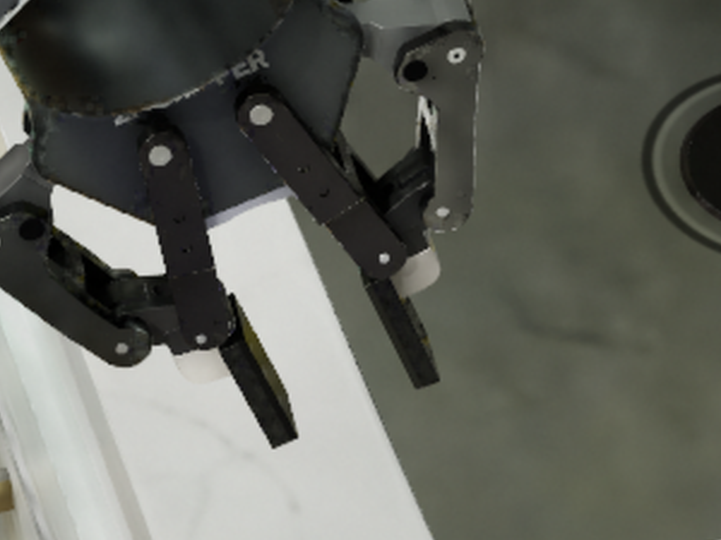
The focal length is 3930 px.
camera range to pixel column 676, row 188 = 1.7 m
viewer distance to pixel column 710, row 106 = 1.7 m
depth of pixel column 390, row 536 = 1.2 m
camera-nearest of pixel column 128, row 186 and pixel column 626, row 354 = pixel column 128, row 186
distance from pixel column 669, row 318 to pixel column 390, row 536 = 0.4 m
